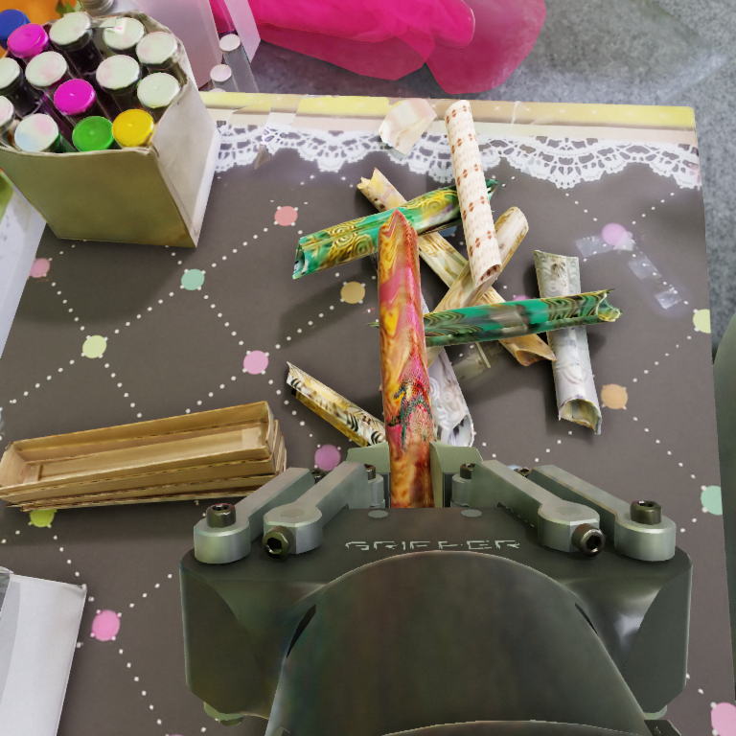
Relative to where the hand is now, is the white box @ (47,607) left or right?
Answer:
left
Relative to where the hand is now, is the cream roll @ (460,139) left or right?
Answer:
right
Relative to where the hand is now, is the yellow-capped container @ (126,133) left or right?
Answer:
left
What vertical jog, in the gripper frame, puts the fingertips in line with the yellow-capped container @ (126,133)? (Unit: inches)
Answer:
up 5.2
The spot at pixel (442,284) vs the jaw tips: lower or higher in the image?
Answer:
Higher
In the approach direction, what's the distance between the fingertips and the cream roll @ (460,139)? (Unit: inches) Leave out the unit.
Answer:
5.6
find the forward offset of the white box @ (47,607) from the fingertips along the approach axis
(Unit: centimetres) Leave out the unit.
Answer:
3.8
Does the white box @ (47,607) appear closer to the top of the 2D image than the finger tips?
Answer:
No
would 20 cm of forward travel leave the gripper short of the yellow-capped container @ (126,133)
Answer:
No
